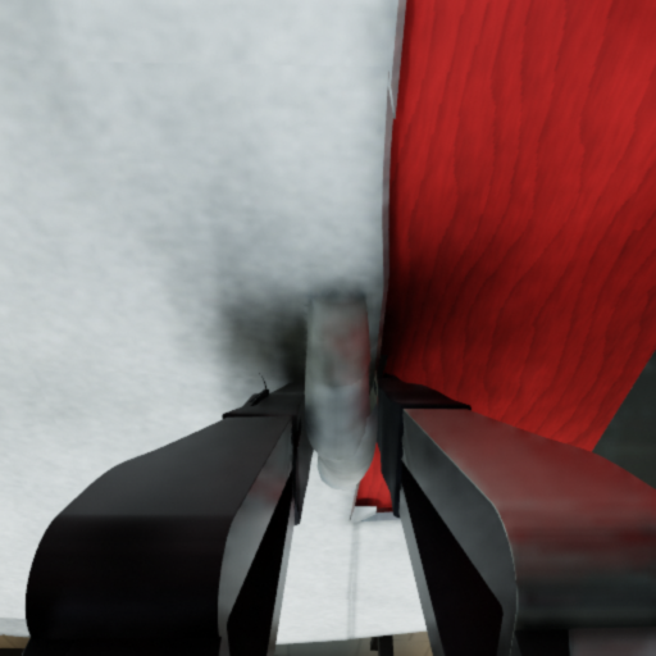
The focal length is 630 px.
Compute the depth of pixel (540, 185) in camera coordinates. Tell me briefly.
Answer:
I'd say 10.4 cm.
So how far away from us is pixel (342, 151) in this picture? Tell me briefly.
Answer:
That's 9.4 cm.
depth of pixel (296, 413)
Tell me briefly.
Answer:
It's about 11.2 cm away.
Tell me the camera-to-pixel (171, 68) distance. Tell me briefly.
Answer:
Approximately 8.5 cm.
